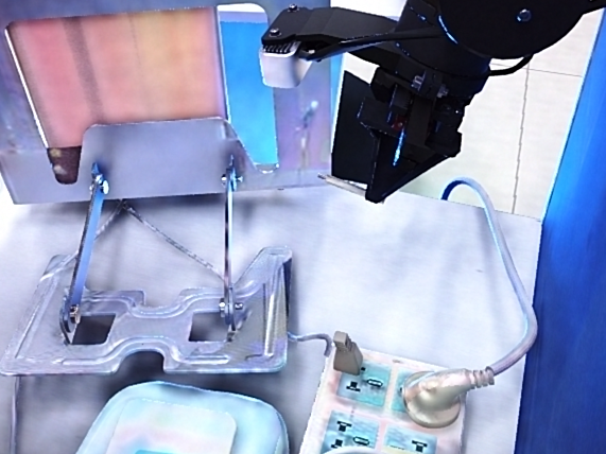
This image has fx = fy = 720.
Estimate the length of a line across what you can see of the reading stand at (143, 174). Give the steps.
Physical span ≈ 27.8 cm
Edges: (5, 185), (331, 161)
Span in the image = √((331 − 5)² + (185 − 161)²) = 327 px
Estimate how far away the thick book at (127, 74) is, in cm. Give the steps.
Physical span ≈ 15.3 cm
Edges: (25, 85), (223, 65)
Span in the image = √((223 − 25)² + (85 − 65)²) = 199 px
Depth = focal length × physical span / span in the image = 720 × 15.3 / 199 = 55.4 cm
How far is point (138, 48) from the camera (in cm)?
53.2
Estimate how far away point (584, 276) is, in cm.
33.8
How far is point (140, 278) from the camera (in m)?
0.596
